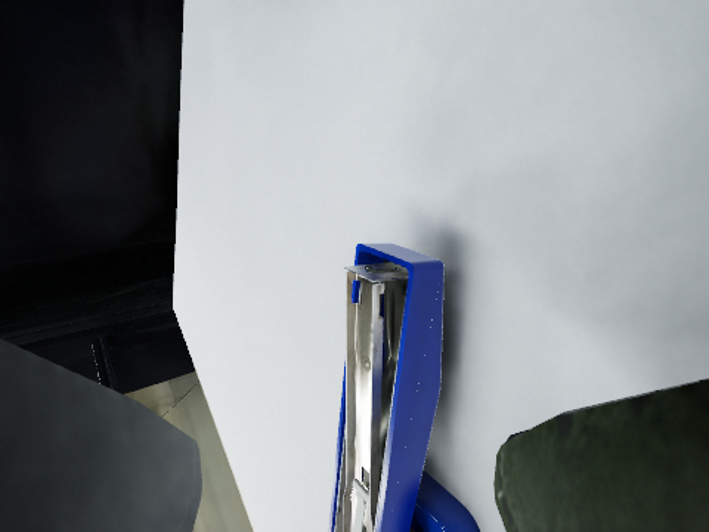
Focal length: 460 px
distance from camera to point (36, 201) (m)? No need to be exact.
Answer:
From where the picture was taken, point (36, 201) is about 1.17 m away.
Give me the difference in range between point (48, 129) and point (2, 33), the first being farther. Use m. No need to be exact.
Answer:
With point (2, 33) set to zero depth, point (48, 129) sits at 0.17 m.
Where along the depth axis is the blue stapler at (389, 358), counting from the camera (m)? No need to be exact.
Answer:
The z-distance from the camera to the blue stapler at (389, 358) is 0.14 m.
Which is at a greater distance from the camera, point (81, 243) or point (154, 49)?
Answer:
When point (81, 243) and point (154, 49) are compared by camera distance, the farther is point (81, 243).
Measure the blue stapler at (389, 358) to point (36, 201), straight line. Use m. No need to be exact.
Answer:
The 3D distance between the blue stapler at (389, 358) and point (36, 201) comes to 1.35 m.
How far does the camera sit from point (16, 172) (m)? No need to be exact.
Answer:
Point (16, 172) lies at roughly 1.10 m from the camera.
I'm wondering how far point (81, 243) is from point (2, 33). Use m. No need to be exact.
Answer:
Going straight from point (2, 33) to point (81, 243) covers 0.59 m.
